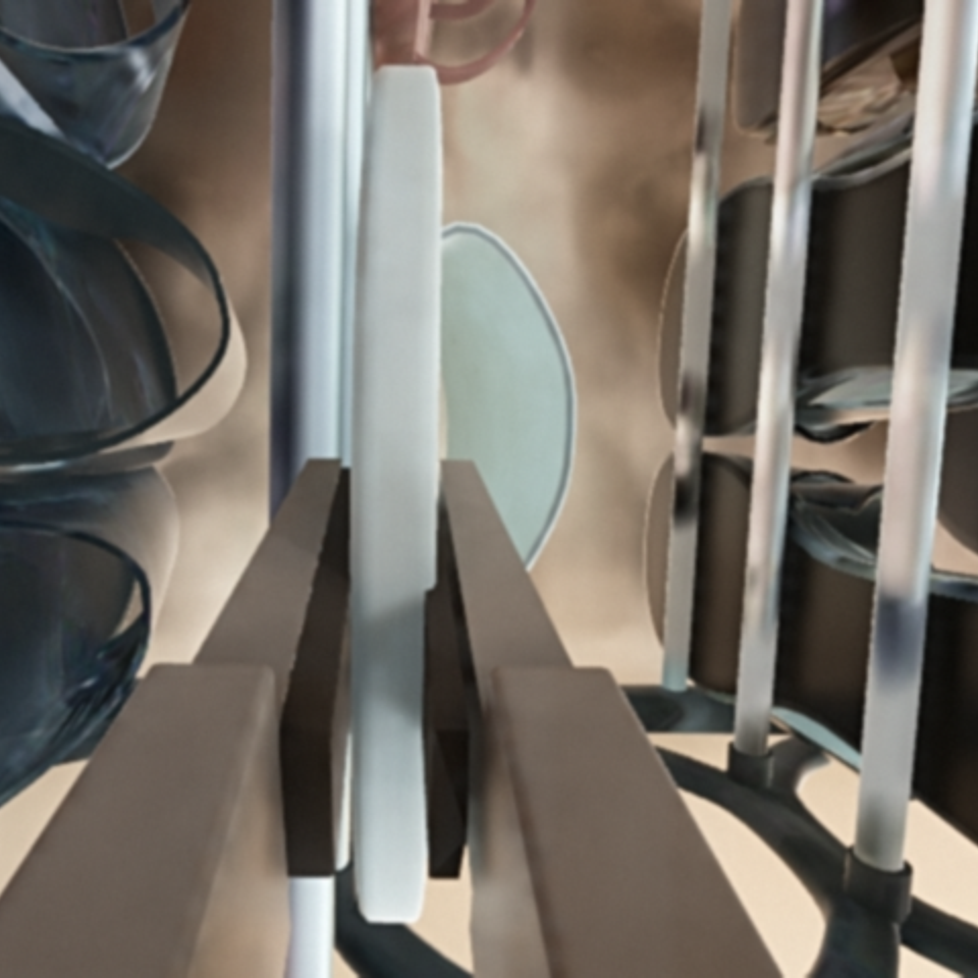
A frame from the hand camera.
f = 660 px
Point the gripper at the metal shoe rack near 889,911: going by the camera picture, up or down? Return JSON.
Answer: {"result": "down"}
Determine how far the end effector tips are from the dark slide near 51,353. [cm] Return JSON.
Answer: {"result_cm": 20.0}
How far ahead of your fingertips is the metal shoe rack near 889,911, counting only the way the gripper faces (cm)? Return JSON.
Answer: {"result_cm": 4.0}
